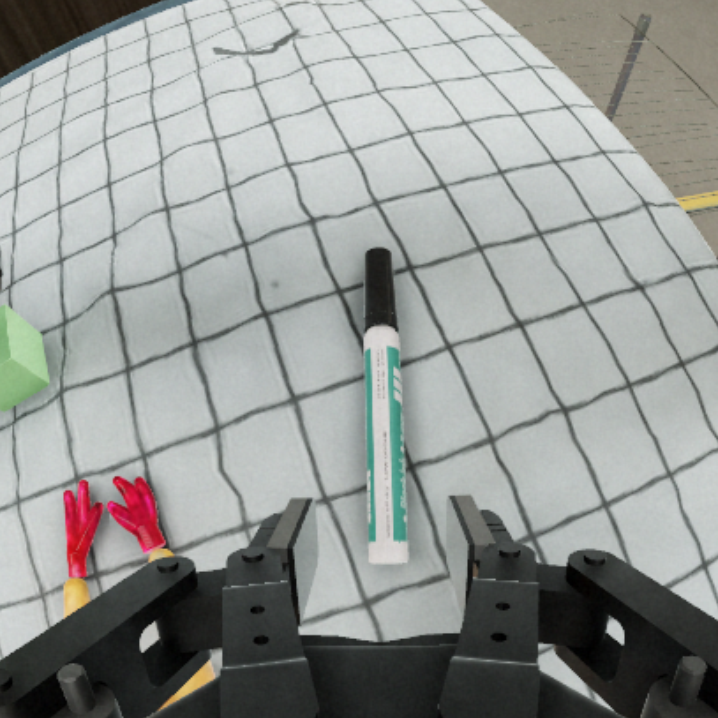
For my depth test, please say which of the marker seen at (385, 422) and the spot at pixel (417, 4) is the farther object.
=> That would be the spot at pixel (417, 4).
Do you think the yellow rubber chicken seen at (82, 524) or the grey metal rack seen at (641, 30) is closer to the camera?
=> Looks like the yellow rubber chicken.
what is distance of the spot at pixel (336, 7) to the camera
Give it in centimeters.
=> I'd say 39 centimeters.
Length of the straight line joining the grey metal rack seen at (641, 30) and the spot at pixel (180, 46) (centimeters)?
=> Estimated: 68 centimeters.
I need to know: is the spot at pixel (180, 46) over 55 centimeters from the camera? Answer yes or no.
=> no
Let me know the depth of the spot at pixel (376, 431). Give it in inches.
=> Roughly 8 inches.
